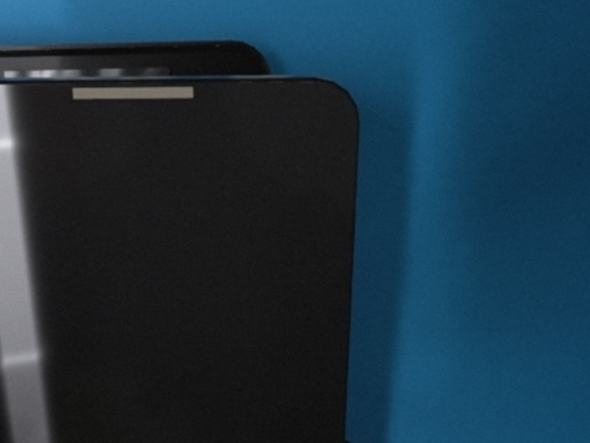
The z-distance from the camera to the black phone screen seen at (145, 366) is 3.5 inches.
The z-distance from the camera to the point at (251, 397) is 3.7 inches.
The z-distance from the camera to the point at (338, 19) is 4.4 inches.
